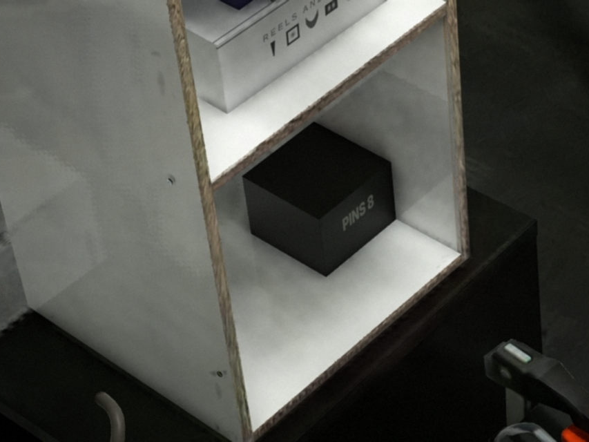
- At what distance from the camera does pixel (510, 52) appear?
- 2.90 m
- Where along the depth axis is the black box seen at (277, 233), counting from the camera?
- 1.90 m
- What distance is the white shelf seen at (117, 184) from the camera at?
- 1.63 m
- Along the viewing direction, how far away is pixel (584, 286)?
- 2.54 m
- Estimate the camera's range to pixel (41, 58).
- 1.60 m
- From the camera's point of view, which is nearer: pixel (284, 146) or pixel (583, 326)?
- pixel (284, 146)
